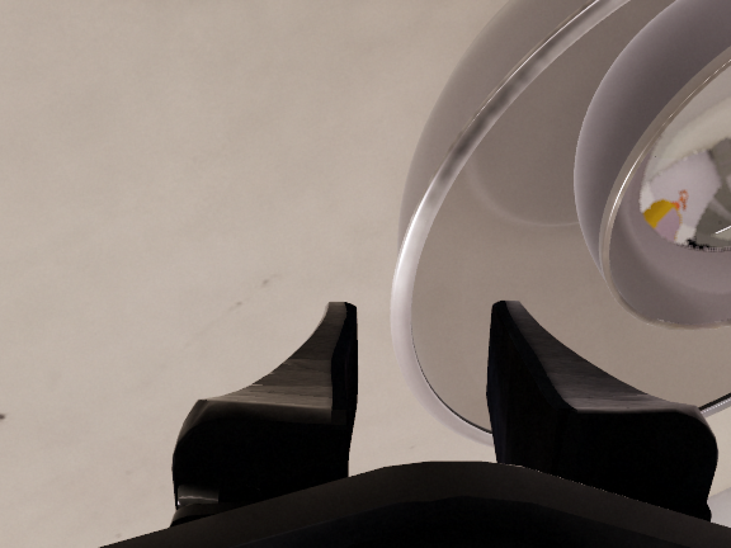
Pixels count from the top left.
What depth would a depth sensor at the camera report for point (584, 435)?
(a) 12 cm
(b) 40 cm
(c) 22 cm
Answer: a
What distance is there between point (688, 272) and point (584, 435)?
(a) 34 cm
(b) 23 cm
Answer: b
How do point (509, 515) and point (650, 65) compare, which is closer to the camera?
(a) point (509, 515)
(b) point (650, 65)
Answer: a
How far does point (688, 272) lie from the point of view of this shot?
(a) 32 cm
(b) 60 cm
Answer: a
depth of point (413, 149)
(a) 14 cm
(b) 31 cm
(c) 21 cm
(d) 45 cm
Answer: b
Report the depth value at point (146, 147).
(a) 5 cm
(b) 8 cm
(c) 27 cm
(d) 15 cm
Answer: c
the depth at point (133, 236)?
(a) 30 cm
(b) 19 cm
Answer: a
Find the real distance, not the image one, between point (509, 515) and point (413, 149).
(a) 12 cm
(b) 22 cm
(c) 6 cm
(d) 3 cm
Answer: b
